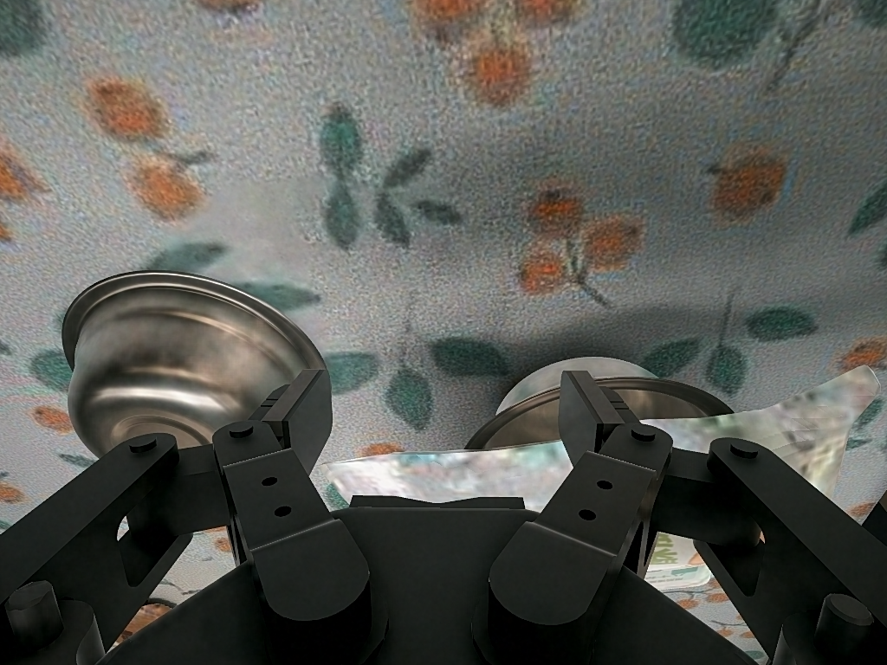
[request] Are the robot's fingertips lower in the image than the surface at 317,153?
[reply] yes
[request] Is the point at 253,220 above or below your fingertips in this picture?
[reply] above
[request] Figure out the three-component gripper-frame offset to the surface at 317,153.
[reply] left 48 mm, up 75 mm, forward 49 mm
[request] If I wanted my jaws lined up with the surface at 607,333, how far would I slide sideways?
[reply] right 76 mm
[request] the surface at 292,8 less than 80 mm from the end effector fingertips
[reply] no
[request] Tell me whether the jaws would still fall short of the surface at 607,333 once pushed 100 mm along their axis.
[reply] no
